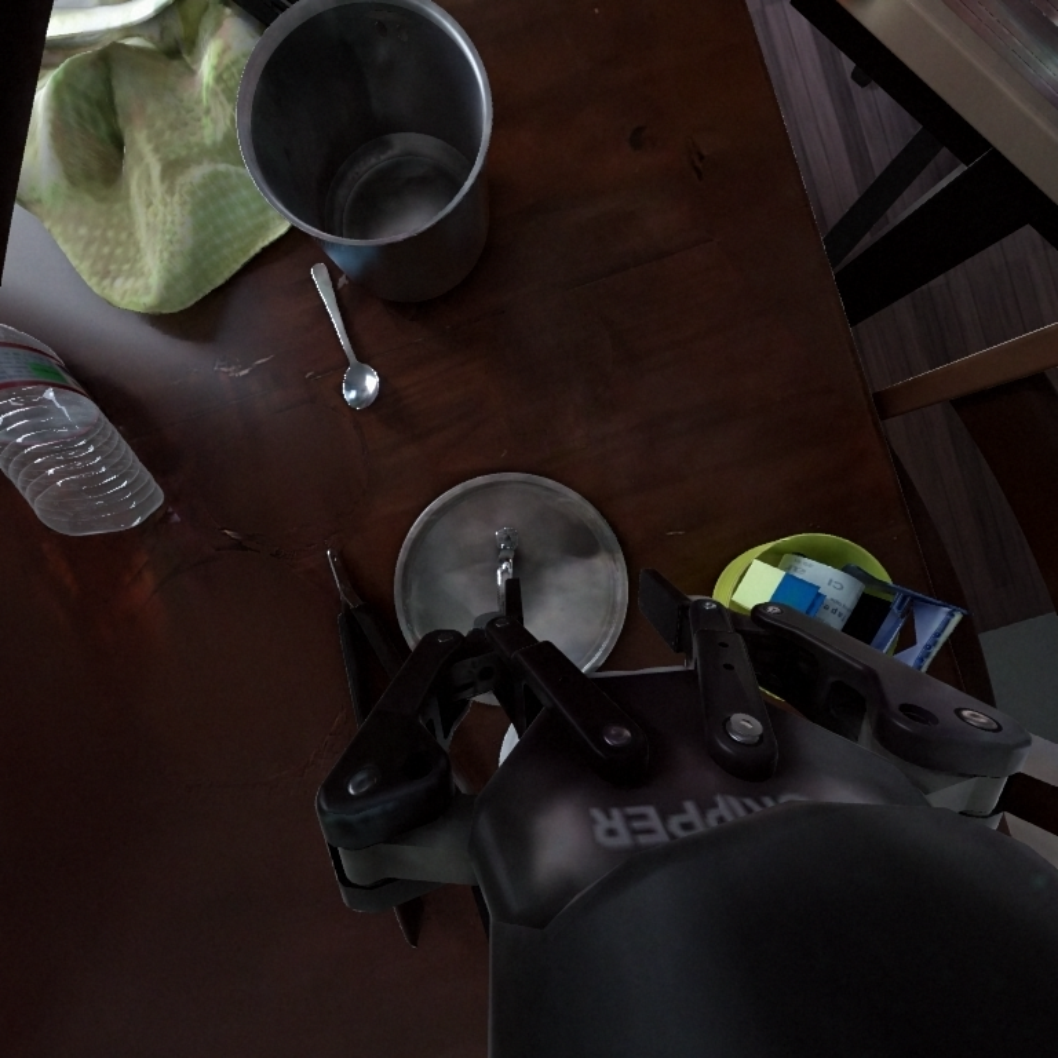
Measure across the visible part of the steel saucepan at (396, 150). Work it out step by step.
Real size ≈ 14.8 cm
Opposite edges: (241, 150), (487, 150)
Apparent size = 487 − 241 = 246 px
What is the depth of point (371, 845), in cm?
6.3
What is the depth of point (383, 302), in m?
0.293
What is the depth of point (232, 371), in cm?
29.6
